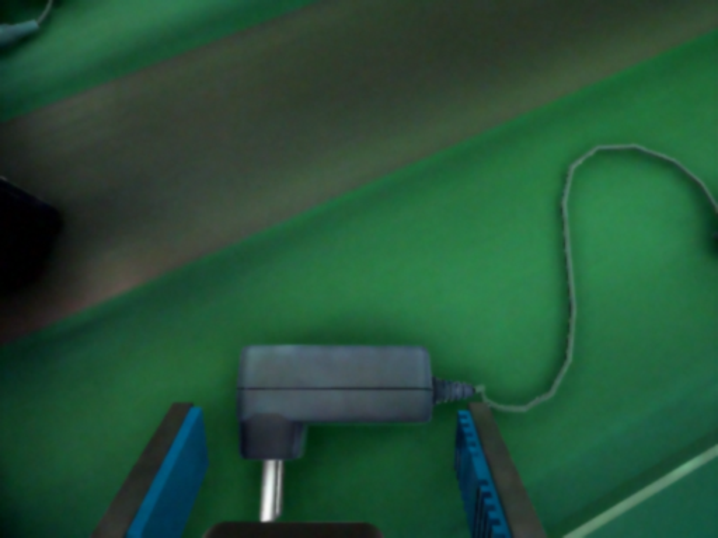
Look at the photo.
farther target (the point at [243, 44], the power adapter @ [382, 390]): The point at [243, 44].
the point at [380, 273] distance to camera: 21 centimetres.
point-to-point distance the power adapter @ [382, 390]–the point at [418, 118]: 13 centimetres.
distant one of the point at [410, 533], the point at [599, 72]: The point at [599, 72].
